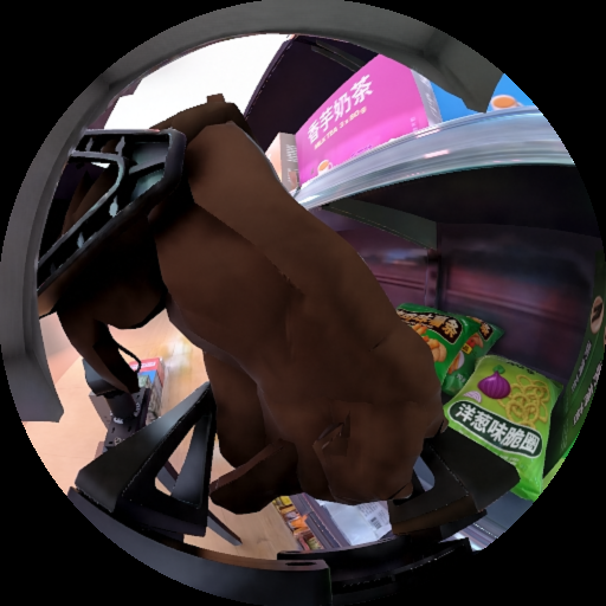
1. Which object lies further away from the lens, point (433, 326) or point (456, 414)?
Point (433, 326) is further away.
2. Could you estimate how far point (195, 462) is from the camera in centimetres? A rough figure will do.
The camera is 7 centimetres from point (195, 462).
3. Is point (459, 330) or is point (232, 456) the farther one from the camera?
Point (459, 330) is deeper.
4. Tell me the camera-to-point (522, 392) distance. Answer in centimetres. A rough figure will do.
I'd estimate 11 centimetres.
